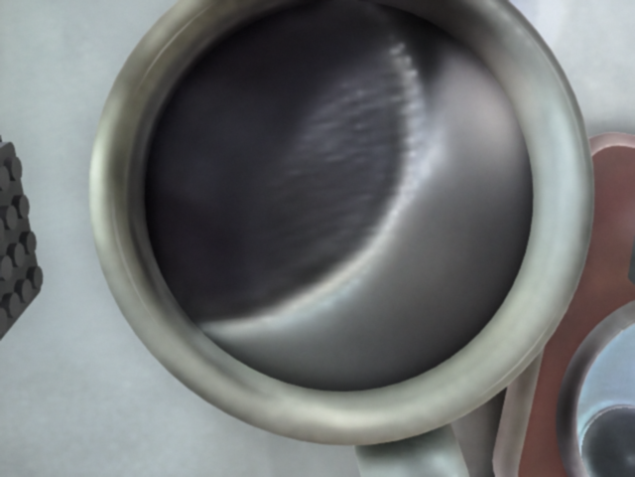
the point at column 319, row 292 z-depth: 9.3 centimeters
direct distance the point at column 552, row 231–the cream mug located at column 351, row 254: 2.6 centimeters
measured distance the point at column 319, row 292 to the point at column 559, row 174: 3.4 centimeters
